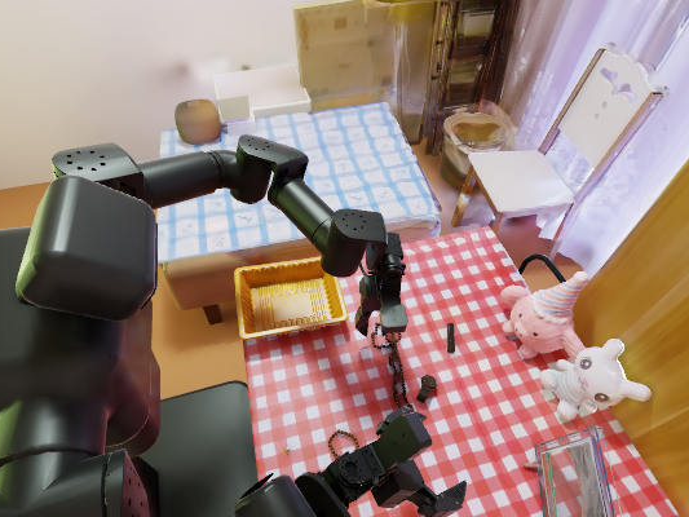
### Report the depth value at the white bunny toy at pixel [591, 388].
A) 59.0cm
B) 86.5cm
B

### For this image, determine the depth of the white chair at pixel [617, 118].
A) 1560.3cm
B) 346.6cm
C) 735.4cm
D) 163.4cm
D

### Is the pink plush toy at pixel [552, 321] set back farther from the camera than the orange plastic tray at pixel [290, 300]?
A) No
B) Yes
A

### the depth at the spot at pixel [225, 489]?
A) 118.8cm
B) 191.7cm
A

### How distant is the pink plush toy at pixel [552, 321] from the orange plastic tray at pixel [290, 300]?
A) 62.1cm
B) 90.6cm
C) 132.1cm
A

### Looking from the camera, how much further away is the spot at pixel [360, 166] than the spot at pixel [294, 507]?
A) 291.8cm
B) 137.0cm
B

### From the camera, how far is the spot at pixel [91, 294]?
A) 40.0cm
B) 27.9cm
A

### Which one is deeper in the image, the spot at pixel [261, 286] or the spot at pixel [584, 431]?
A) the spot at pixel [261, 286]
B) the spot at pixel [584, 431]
A

